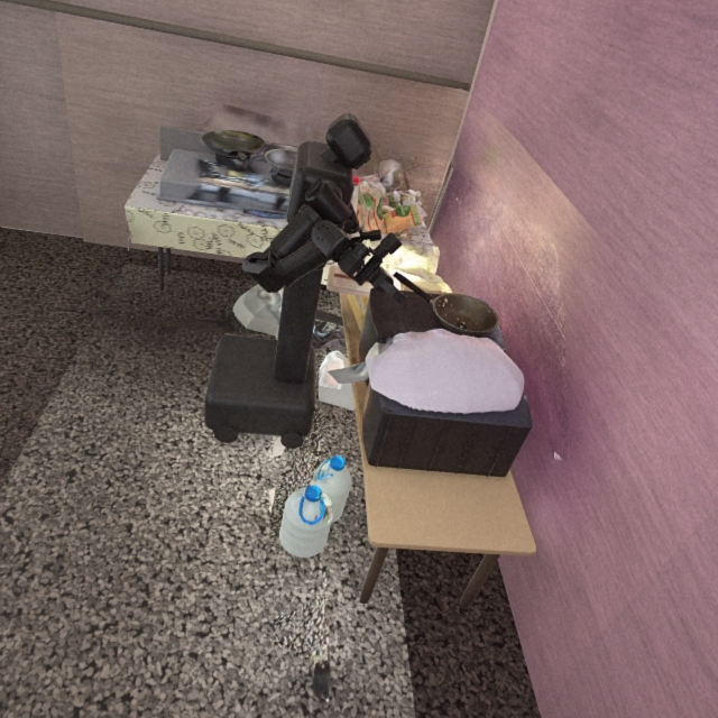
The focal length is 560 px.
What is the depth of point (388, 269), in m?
2.78
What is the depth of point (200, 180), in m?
2.63
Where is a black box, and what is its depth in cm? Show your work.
Position in the image: (471, 450)
Opposite edges: (362, 424), (528, 434)
Size in the image = sqrt((528 - 362)^2 + (434 - 424)^2) = 166 px
Actual size: about 52.5 cm
Depth = focal length * actual size / size in the image = 560 * 52.5 / 166 = 177.1 cm
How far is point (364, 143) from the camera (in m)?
1.84
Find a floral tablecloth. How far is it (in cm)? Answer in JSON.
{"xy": [230, 240], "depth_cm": 268.5}
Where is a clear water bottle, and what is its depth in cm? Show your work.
Position in the image: (295, 532)
Opposite edges: (282, 517), (329, 528)
Size in the image = sqrt((329 - 282)^2 + (528 - 517)^2) = 48 px
Actual size: about 17.1 cm
Depth = focal length * actual size / size in the image = 560 * 17.1 / 48 = 199.5 cm
